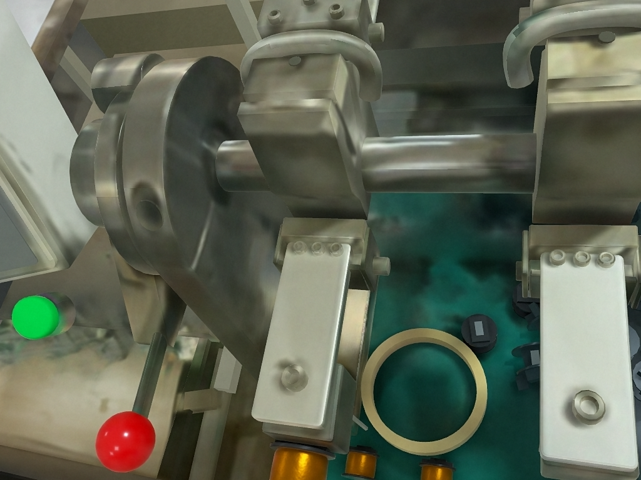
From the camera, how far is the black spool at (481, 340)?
46.4 cm
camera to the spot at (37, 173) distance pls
30.8 cm
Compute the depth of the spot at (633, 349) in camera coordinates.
43.1 cm
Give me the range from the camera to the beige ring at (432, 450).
44.1 cm
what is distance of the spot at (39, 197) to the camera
30.5 cm
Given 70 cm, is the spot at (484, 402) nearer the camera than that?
Yep
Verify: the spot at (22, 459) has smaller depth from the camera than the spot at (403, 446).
Nope
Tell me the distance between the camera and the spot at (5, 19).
30.7 cm
